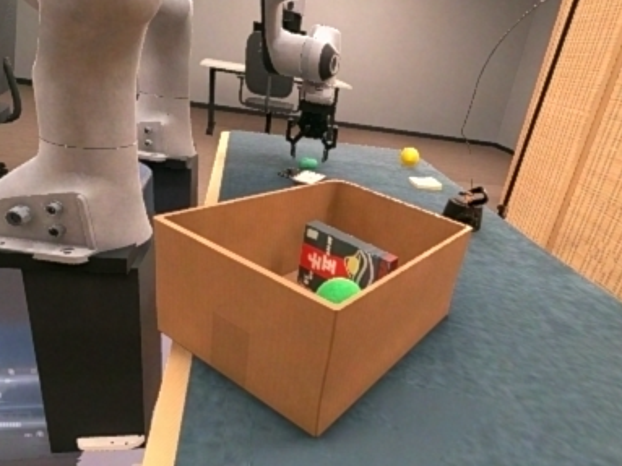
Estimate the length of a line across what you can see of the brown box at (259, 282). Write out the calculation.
True size ≈ 30.9 cm
Endpoints: (154, 244), (418, 341)
Size in pixels = sqrt((418 - 154)^2 + (341 - 244)^2) = 281 px
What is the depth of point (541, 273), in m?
0.794
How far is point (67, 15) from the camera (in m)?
0.433
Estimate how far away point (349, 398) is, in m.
0.404
